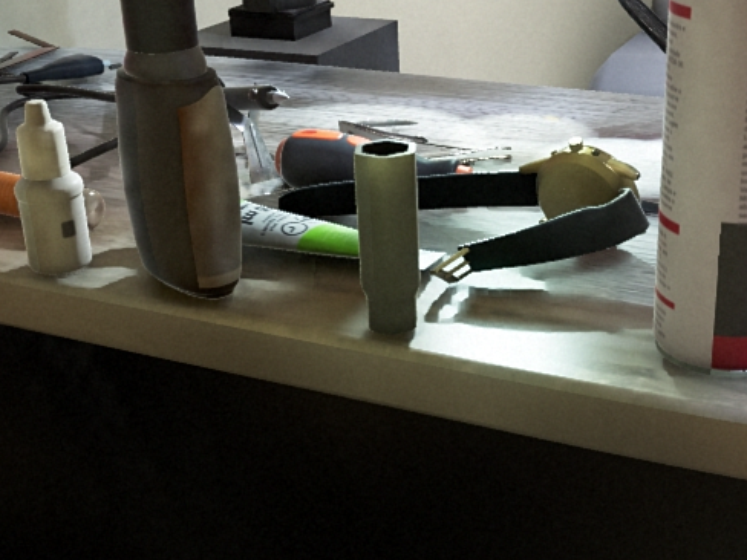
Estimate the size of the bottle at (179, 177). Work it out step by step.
Actual size ≈ 9.4 cm
Edges: (166, 53), (193, 296)
Size in the image = √((193 - 166)² + (296 - 53)²) = 244 px
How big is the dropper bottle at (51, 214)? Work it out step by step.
Actual size ≈ 4.0 cm
Edges: (47, 180), (59, 273)
Size in the image = √((59 - 47)² + (273 - 180)²) = 94 px
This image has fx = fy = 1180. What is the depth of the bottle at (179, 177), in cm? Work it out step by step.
Depth = focal length × actual size / size in the image = 1180 × 9.4 / 244 = 45.5 cm
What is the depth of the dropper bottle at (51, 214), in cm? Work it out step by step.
Depth = focal length × actual size / size in the image = 1180 × 4.0 / 94 = 50.2 cm
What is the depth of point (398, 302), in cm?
42.6
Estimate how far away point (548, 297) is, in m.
0.460
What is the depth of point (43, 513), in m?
0.571
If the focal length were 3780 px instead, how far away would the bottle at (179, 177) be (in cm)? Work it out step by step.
Depth = focal length × actual size / size in the image = 3780 × 9.4 / 244 = 145.6 cm
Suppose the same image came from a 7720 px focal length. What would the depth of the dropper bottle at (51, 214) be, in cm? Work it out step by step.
Depth = focal length × actual size / size in the image = 7720 × 4.0 / 94 = 328.5 cm
